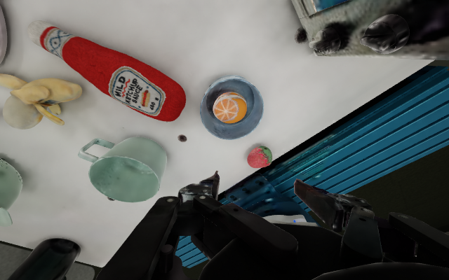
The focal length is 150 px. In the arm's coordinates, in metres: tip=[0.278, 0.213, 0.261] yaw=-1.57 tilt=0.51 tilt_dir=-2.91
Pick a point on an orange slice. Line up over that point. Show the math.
Orange slice: at (232, 111)
Where the gripper would land: (236, 122)
Gap right in the image: about -0.016 m
Gap up in the image: about 0.040 m
Image right, in the arm's axes = (cos(yaw), sin(yaw)) = (cos(-1.57), sin(-1.57)) = (0.001, -1.000)
Image up, in the arm's axes = (-sin(yaw), cos(yaw)) = (1.000, 0.001)
Move = gap right * image right + gap up * image up = -0.016 * (0.001, -1.000) + 0.040 * (1.000, 0.001) = (0.040, 0.016) m
Goal = tip + move = (0.278, 0.213) + (0.040, 0.016) = (0.318, 0.229) m
Length of the move = sqrt(0.040^2 + 0.016^2) = 0.043 m
Already lined up (within 0.02 m)? 0.043 >= 0.02, so no
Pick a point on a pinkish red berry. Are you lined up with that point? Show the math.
Pinkish red berry: at (262, 160)
Where the gripper would land: (236, 122)
Gap right in the image: about 0.058 m
Gap up in the image: about -0.075 m
Image right, in the arm's axes = (cos(yaw), sin(yaw)) = (cos(-1.57), sin(-1.57)) = (0.001, -1.000)
Image up, in the arm's axes = (-sin(yaw), cos(yaw)) = (1.000, 0.001)
Move = gap right * image right + gap up * image up = 0.058 * (0.001, -1.000) + (-0.075) * (1.000, 0.001) = (-0.075, -0.058) m
Goal = tip + move = (0.278, 0.213) + (-0.075, -0.058) = (0.203, 0.155) m
Length of the move = sqrt((-0.075)^2 + (-0.058)^2) = 0.095 m
Lined up (within 0.02 m)? 0.095 >= 0.02, so no
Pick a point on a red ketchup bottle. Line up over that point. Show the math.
Red ketchup bottle: at (125, 88)
Where the gripper would land: (236, 122)
Gap right in the image: about -0.179 m
Gap up in the image: about 0.083 m
Image right, in the arm's axes = (cos(yaw), sin(yaw)) = (cos(-1.57), sin(-1.57)) = (0.001, -1.000)
Image up, in the arm's axes = (-sin(yaw), cos(yaw)) = (1.000, 0.001)
Move = gap right * image right + gap up * image up = -0.179 * (0.001, -1.000) + 0.083 * (1.000, 0.001) = (0.083, 0.179) m
Goal = tip + move = (0.278, 0.213) + (0.083, 0.179) = (0.361, 0.392) m
Length of the move = sqrt(0.083^2 + 0.179^2) = 0.197 m
Already lined up (within 0.02 m)? 0.197 >= 0.02, so no
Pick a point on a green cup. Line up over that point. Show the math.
Green cup: at (133, 180)
Where the gripper would land: (236, 122)
Gap right in the image: about -0.243 m
Gap up in the image: about -0.143 m
Image right, in the arm's axes = (cos(yaw), sin(yaw)) = (cos(-1.57), sin(-1.57)) = (0.001, -1.000)
Image up, in the arm's axes = (-sin(yaw), cos(yaw)) = (1.000, 0.001)
Move = gap right * image right + gap up * image up = -0.243 * (0.001, -1.000) + (-0.143) * (1.000, 0.001) = (-0.143, 0.243) m
Goal = tip + move = (0.278, 0.213) + (-0.143, 0.243) = (0.135, 0.456) m
Length of the move = sqrt((-0.143)^2 + 0.243^2) = 0.282 m
Already lined up (within 0.02 m)? 0.282 >= 0.02, so no
